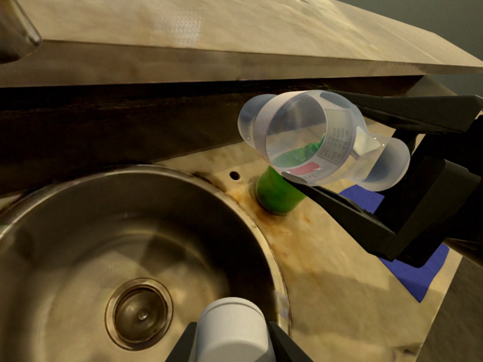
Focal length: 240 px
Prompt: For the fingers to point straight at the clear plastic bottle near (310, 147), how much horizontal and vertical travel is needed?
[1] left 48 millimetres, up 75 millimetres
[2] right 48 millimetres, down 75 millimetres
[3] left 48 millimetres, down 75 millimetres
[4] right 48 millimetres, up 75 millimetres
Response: [4] right 48 millimetres, up 75 millimetres

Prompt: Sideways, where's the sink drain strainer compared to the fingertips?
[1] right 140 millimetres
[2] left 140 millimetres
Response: [2] left 140 millimetres

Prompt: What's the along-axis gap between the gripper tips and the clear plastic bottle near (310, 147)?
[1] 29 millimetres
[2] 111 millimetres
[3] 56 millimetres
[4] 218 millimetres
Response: [3] 56 millimetres

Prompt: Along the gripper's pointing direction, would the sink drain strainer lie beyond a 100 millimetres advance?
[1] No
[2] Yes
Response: [2] Yes

